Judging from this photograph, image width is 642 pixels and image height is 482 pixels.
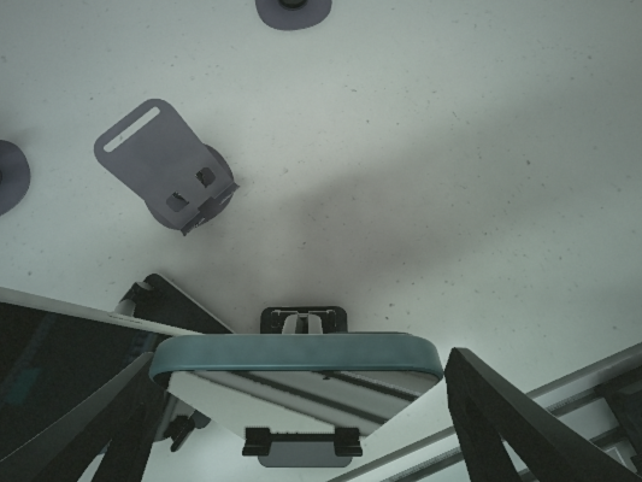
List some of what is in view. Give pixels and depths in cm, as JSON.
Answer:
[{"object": "round dark phone stand", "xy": [183, 182], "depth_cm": 20.3}]

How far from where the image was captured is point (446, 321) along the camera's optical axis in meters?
0.240

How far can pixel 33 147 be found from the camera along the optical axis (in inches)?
10.21

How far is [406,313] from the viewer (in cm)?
24.0

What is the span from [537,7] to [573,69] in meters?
0.081

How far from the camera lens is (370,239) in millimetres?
253

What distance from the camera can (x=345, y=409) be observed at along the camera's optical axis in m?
0.093

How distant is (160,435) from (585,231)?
0.365 meters

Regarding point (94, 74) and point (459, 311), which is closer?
point (459, 311)

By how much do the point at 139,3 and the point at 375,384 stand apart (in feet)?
1.434

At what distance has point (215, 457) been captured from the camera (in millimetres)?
210

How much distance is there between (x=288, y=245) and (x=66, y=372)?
0.551 feet

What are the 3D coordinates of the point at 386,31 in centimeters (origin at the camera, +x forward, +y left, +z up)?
(30.3, -6.8, 22.1)

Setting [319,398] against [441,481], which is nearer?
[319,398]

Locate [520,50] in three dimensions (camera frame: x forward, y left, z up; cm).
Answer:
(30.3, -20.4, 19.6)

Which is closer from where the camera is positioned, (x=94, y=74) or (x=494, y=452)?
(x=494, y=452)

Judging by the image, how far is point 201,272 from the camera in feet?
0.787

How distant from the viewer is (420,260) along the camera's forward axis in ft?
0.821
